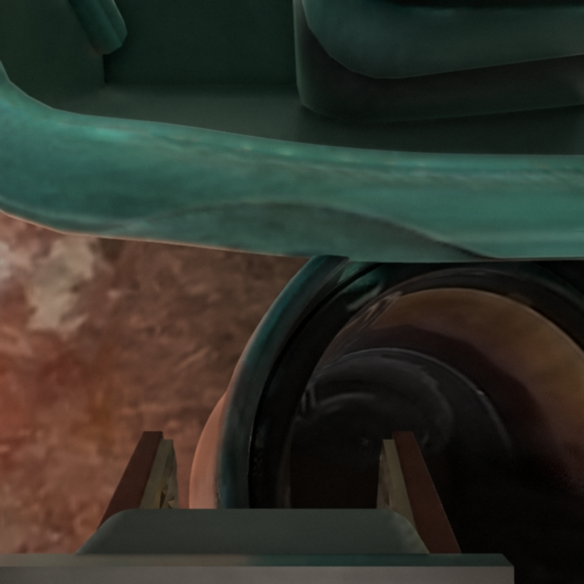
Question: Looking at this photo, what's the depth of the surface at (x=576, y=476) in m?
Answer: Around 0.168 m

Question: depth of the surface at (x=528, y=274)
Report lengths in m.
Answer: Around 0.145 m

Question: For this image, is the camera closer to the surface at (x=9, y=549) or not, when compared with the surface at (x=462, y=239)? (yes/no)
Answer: No

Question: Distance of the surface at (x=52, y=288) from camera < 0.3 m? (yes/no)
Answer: Yes

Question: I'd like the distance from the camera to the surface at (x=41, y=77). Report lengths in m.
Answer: Around 0.171 m

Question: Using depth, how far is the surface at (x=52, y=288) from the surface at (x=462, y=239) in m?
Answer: Around 0.137 m

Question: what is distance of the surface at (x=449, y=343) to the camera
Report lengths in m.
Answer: Around 0.172 m

